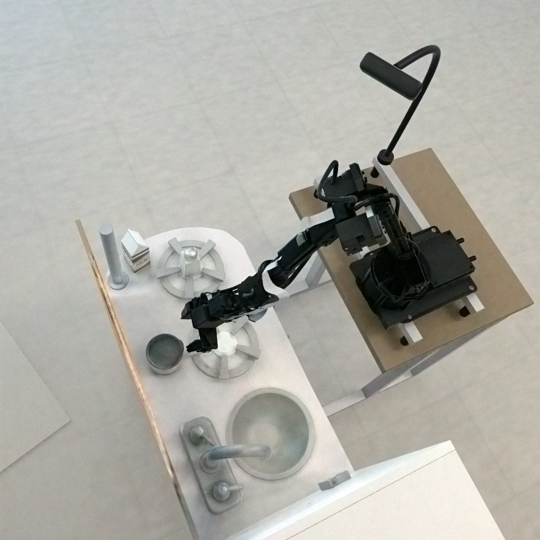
distant one of the can at column 163, row 354, the spout at column 247, row 452 ... the can
spatial distance the can at column 163, row 354 to the spout at column 247, row 452 ... 9.9 inches
the spot at column 494, row 286/the tap handle at column 221, row 490 farther from lens ... the spot at column 494, row 286
the container at column 190, row 269 depth from viewpoint ... 41.9 inches
direct distance the spot at column 494, row 286–the tap handle at column 221, row 490 ... 25.6 inches
viewer distance to the spot at column 312, row 277 ... 62.9 inches
the spot at column 382, row 208 z distance from camera ... 25.8 inches
far object the spot at column 241, row 420 vs the spot at column 384, row 239 ... the spot at column 241, row 420
